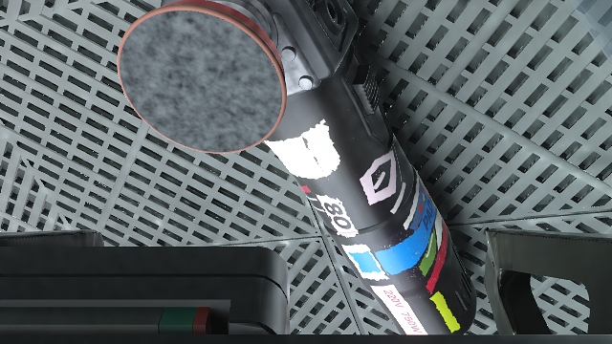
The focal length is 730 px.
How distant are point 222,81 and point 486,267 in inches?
6.24

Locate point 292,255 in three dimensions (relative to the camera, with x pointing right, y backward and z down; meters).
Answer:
(-0.010, -0.540, 0.062)

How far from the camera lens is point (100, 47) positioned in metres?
0.449

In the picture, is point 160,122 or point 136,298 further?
point 160,122

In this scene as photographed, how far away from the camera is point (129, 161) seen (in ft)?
1.656

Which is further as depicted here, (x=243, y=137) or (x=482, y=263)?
(x=482, y=263)

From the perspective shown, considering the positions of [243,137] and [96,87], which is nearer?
[243,137]

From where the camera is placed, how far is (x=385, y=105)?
440 millimetres

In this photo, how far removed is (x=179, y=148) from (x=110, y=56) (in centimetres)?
7.6

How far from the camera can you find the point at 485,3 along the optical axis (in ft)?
1.247

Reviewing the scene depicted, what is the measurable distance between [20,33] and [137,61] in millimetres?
200

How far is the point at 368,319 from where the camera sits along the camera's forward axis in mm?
567

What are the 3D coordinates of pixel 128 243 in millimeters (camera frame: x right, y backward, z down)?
(-136, -560, 55)

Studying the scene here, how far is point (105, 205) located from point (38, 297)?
471 mm

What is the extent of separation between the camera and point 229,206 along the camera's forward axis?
52.2 cm

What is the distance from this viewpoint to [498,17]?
0.383 metres

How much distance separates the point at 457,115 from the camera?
1.423 feet
